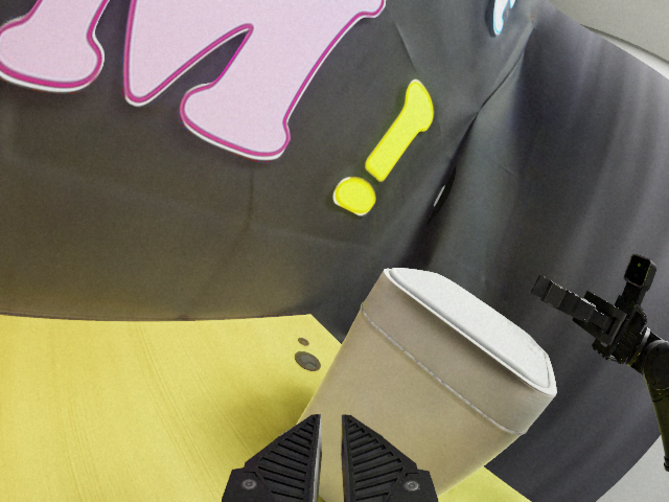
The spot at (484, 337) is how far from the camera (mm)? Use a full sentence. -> Along the camera's viewing axis, the spot at (484, 337) is 208 mm out.
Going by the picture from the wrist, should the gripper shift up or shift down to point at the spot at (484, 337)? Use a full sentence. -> Per the wrist feed, pointing the jaws at the spot at (484, 337) needs a move up.
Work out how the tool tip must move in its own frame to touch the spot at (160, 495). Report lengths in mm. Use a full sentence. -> The arm brings its fingertips to the spot at (160, 495) by translating the gripper 184 mm left, 174 mm down and 67 mm forward.
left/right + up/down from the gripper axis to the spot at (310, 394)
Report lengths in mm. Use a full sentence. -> The in-plane displacement from the gripper axis to the spot at (310, 394) amounts to 41 mm left and 180 mm down.
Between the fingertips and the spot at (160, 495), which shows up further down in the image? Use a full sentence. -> In the image, the spot at (160, 495) appears further down.
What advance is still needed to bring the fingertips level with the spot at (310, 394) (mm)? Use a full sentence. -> Along the tool axis, the spot at (310, 394) sits beyond the tool tip by 353 mm.
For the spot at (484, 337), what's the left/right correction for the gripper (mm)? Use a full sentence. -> Measured left/right from the fingertips, the spot at (484, 337) sits 125 mm right.
